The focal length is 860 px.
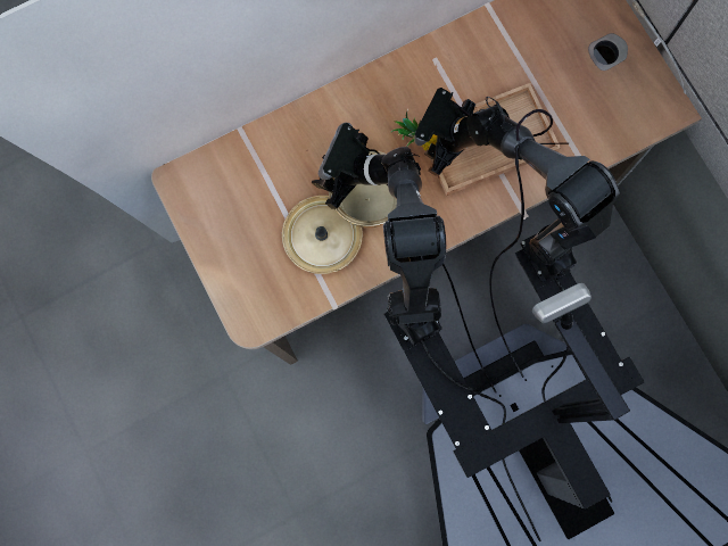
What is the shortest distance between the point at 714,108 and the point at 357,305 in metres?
1.149

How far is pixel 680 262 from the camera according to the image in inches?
90.81

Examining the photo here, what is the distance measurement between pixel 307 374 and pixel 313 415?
11.9 cm

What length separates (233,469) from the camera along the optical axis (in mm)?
2456

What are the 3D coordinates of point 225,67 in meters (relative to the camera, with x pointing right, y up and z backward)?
(-0.248, 0.368, -1.539)

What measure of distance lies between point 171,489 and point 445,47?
1.447 metres

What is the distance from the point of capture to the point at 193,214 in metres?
1.830

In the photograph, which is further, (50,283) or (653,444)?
(50,283)

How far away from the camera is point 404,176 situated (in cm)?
149.4

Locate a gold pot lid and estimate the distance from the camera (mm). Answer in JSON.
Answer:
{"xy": [311, 224], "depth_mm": 1805}

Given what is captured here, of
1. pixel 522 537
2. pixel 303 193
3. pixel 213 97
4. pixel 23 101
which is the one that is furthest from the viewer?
pixel 522 537

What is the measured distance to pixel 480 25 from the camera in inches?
74.23

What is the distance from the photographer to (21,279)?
2581 mm

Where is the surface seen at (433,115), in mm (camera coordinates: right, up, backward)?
(132, 298, -1624)

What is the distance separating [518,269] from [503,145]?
1102 mm

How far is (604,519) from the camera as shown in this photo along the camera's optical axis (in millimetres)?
2097

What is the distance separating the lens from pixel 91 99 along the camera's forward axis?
1.402m

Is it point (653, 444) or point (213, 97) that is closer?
point (213, 97)
